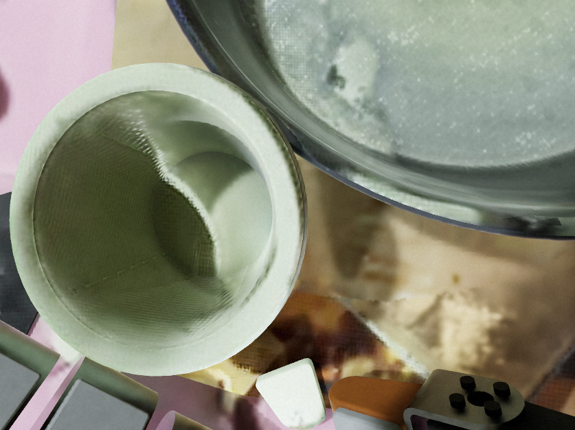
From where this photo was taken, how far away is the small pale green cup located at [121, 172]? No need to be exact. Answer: Roughly 5 inches.
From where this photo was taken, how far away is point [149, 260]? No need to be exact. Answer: Roughly 5 inches.
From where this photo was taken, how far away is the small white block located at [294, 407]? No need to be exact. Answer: Roughly 6 inches.
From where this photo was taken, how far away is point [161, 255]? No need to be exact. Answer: Roughly 6 inches.
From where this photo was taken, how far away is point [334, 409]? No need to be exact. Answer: Roughly 5 inches.
